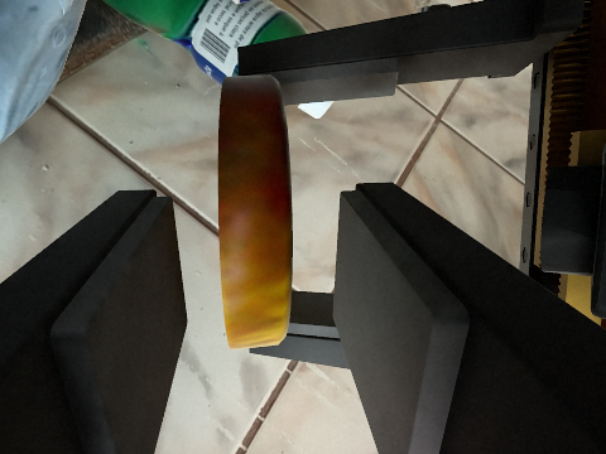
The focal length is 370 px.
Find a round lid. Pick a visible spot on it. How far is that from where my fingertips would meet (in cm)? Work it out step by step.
Where the fingertips would meet: at (258, 260), depth ~ 6.9 cm
Round lid: at (245, 129), depth ~ 5.8 cm
Forward = object depth - fingertip depth = 5.8 - 6.9 = -1.1 cm
Right of the fingertips ~ -0.2 cm
Down from the fingertips ~ -2.2 cm
Total distance = sqrt(forward**2 + right**2 + down**2) = sqrt((-1.1)**2 + (-0.2)**2 + (-2.2)**2) = 2.5 cm
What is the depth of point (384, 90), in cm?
9.8
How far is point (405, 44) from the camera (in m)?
0.08
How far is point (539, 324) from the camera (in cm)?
2.8
